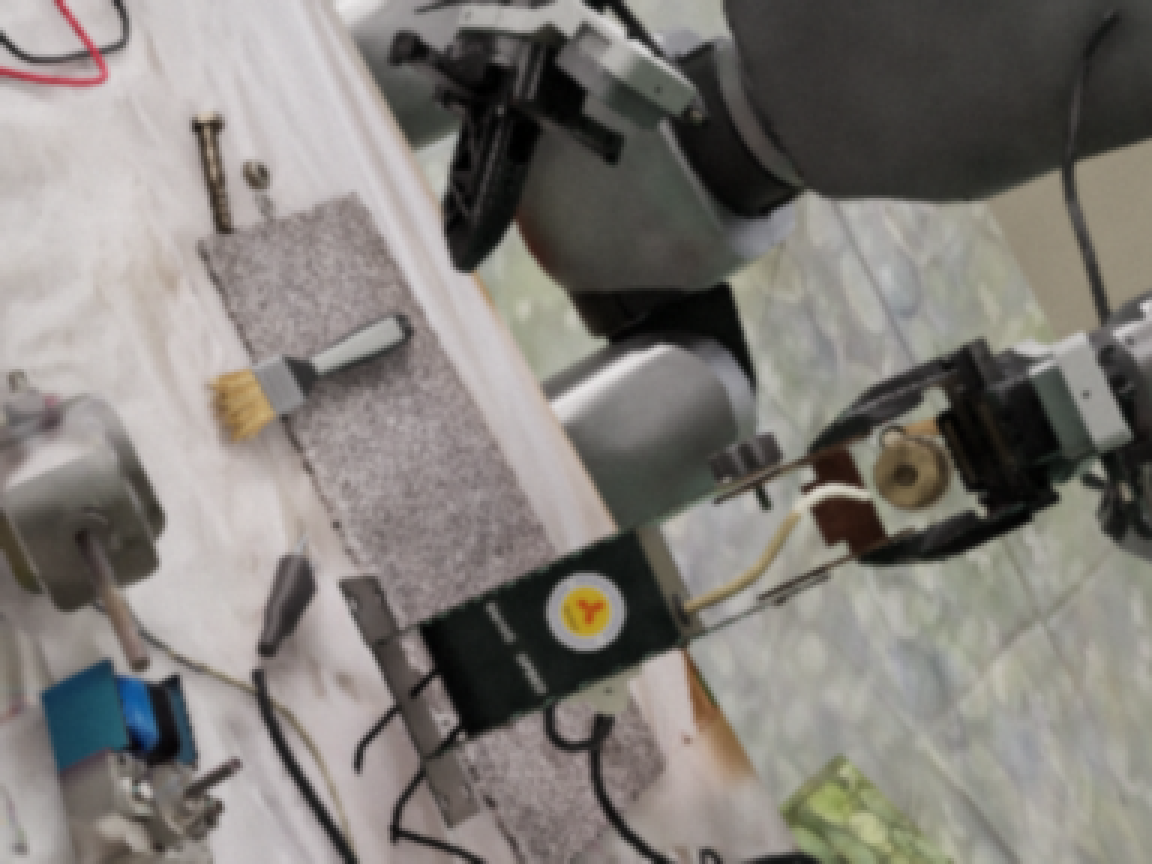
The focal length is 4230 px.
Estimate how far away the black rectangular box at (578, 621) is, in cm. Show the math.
True size ≈ 22.3 cm
Edges: (396, 703), (866, 492)
Size in the image = √((866 − 396)² + (703 − 492)²) = 515 px
Distance from the camera = focal length × true size ÷ size in the image = 4230 × 22.3 ÷ 515 = 183.2 cm
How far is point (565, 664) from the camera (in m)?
1.744
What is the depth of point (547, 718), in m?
1.818
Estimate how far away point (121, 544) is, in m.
1.629
